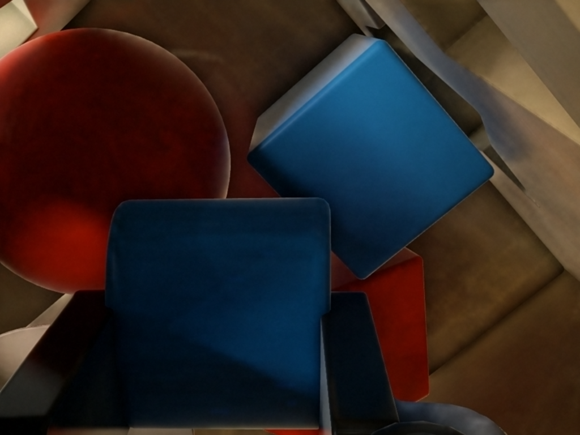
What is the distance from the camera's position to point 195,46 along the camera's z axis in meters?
0.155

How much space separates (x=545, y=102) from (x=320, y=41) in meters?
0.095

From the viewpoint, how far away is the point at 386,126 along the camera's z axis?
0.114 m

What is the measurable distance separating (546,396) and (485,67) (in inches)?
3.43

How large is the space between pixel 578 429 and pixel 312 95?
7.7cm

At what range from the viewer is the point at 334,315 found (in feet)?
0.303

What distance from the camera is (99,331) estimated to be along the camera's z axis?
0.286 ft

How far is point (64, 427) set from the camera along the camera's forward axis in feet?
0.240

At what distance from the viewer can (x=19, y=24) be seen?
0.140m

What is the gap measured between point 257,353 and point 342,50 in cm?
7.0

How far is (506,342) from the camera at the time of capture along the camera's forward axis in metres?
0.164

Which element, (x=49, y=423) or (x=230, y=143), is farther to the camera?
(x=230, y=143)

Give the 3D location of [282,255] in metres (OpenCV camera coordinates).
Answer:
(-0.001, 0.005, 0.093)

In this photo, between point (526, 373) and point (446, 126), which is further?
point (526, 373)

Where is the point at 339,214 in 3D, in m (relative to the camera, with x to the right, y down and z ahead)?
(0.008, -0.001, 0.118)

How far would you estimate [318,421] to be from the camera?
10.0 centimetres

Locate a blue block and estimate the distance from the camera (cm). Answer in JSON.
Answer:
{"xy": [184, 330], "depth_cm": 9.4}

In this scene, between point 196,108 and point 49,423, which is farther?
point 196,108
